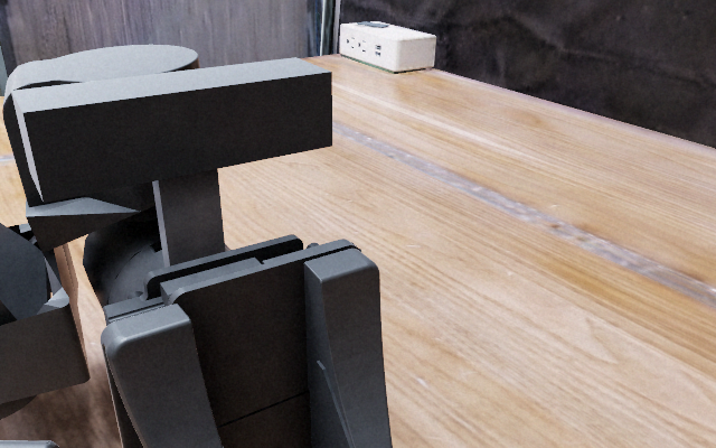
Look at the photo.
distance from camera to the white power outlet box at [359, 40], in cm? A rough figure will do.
92
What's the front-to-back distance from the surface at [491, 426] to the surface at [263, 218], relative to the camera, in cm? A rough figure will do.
18
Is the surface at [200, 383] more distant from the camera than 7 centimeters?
yes
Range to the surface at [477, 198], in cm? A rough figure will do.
50
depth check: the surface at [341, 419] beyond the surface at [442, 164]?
no
